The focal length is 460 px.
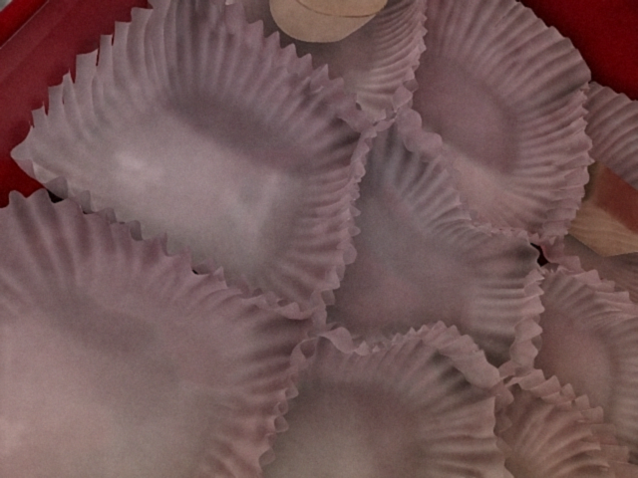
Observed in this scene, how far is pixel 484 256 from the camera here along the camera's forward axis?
0.138 meters

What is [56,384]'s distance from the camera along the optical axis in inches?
3.53

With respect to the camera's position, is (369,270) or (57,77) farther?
(369,270)

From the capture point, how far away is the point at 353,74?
13.9 cm

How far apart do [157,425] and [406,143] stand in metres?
0.091

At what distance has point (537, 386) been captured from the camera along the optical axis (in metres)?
0.118

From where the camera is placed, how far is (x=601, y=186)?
14.4 cm

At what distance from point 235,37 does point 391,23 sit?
6.0 cm

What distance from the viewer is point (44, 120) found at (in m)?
0.074

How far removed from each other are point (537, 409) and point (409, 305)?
0.044 m

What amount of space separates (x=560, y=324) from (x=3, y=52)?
0.159 m

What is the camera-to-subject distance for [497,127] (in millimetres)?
161

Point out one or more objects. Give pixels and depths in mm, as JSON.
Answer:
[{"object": "paper cup", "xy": [259, 197], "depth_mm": 118}]

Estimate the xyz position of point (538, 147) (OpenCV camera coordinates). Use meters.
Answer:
(0.074, -0.031, 0.154)

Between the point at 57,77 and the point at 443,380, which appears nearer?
the point at 57,77

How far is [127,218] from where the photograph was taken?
10.1cm

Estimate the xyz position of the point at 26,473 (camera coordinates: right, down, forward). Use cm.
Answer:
(-5.4, 4.3, 8.4)
